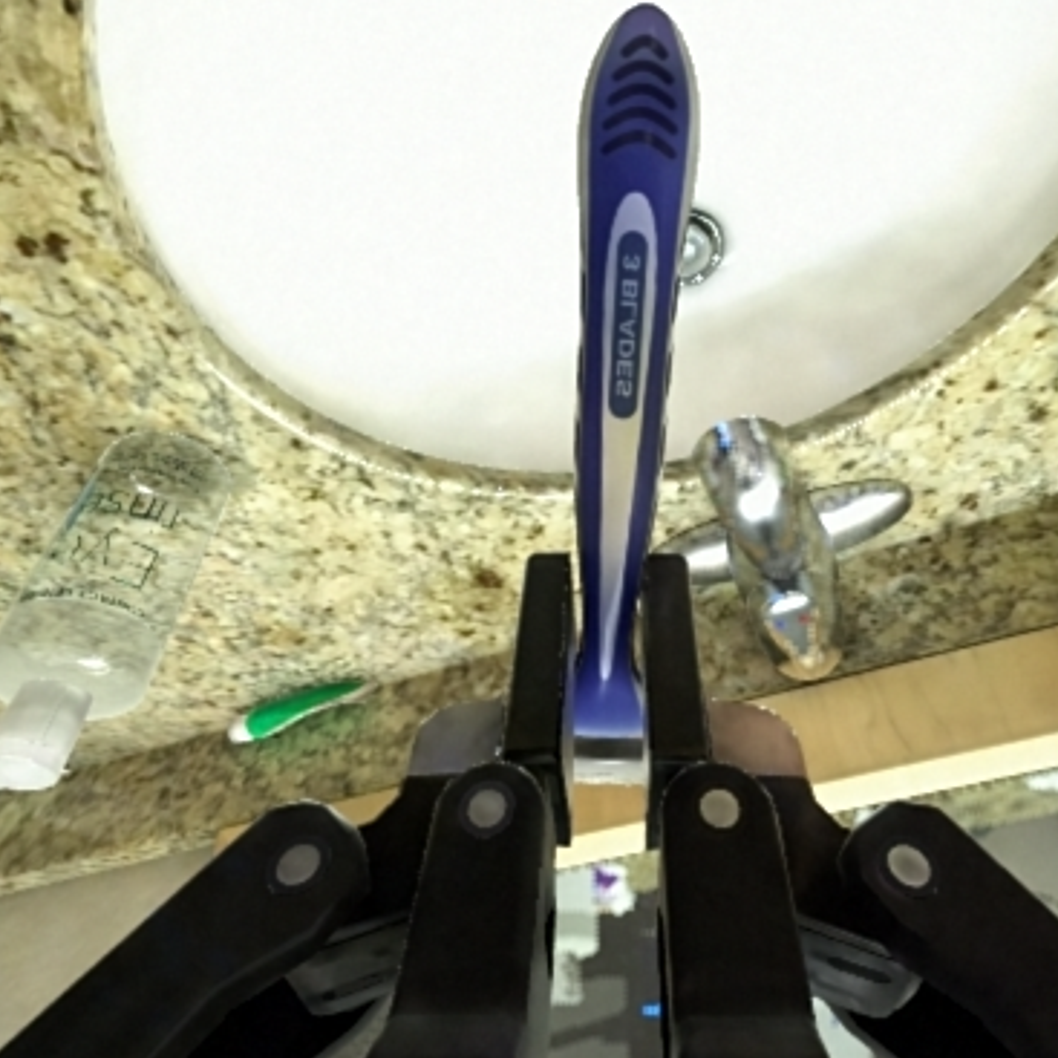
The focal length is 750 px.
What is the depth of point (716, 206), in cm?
46.5
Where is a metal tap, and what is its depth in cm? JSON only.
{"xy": [776, 531], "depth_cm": 32.4}
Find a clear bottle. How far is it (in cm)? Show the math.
Position in the image: (128, 552)
Opposite edges: (59, 679), (201, 444)
Size in pixels = sqrt((201 - 59)^2 + (679 - 444)^2) = 275 px
Physical size: about 12.4 cm
Distance from the camera = focal length * physical size / size in pixels = 750 * 12.4 / 275 = 33.8 cm
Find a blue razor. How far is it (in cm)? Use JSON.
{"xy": [638, 87], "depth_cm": 9.9}
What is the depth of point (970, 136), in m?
0.39
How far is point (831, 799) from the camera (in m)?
0.39
